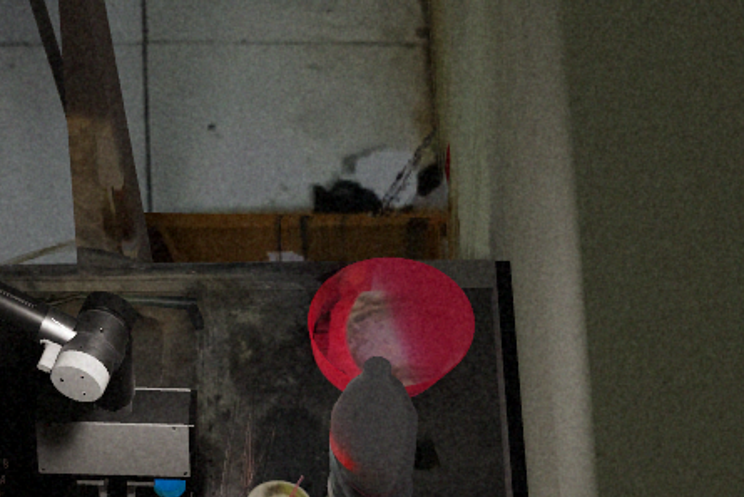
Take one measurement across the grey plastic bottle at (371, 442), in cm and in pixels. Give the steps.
True size ≈ 8.1 cm
Edge pixels: (329, 439), (415, 446)
Apparent size = sqrt((415 - 329)^2 + (446 - 439)^2) = 86 px
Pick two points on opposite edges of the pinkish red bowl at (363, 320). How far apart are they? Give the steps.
True size ≈ 16.5 cm
Edge pixels: (308, 319), (474, 332)
Apparent size = sqrt((474 - 308)^2 + (332 - 319)^2) = 167 px
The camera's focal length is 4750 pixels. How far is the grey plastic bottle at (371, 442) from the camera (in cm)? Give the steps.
Depth = focal length * true size / apparent size = 4750 * 8.1 / 86 = 447.4 cm
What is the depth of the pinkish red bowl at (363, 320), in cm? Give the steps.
Depth = focal length * true size / apparent size = 4750 * 16.5 / 167 = 469.3 cm
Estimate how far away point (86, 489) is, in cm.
455.7
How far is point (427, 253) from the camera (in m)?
5.421
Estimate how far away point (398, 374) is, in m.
4.655
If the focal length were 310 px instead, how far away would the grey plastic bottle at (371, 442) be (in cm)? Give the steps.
Depth = focal length * true size / apparent size = 310 * 8.1 / 86 = 29.2 cm
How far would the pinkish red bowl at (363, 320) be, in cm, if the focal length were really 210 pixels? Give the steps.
Depth = focal length * true size / apparent size = 210 * 16.5 / 167 = 20.7 cm
